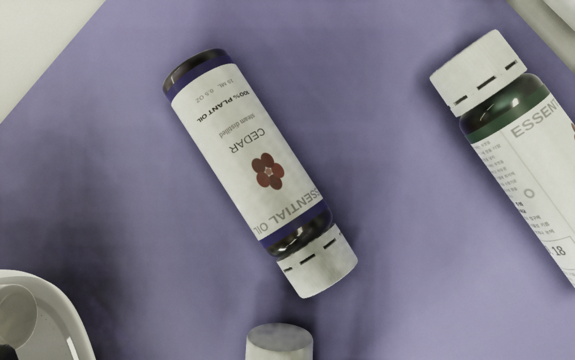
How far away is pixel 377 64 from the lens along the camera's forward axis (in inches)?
6.11

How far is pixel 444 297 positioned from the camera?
15.9cm

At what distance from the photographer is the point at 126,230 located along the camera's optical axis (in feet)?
0.597

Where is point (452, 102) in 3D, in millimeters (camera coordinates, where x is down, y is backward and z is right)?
(-21, -136, 45)

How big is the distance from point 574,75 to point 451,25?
3.7cm

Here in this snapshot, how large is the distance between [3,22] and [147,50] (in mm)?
61

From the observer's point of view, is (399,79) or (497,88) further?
(399,79)

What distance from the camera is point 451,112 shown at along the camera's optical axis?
0.152 meters

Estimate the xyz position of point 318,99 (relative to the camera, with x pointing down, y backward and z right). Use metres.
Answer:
(-0.026, -0.161, 0.010)

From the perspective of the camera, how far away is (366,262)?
0.535 ft

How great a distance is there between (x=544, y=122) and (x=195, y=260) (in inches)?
4.63

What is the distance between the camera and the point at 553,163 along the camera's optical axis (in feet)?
0.411

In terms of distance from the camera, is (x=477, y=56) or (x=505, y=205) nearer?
(x=477, y=56)

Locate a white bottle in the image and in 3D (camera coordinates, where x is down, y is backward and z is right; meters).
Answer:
[226, 127], at (-0.015, -0.144, -0.018)

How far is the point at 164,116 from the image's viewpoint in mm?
173

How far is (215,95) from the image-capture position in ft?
0.475

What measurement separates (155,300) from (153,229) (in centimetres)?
2.6
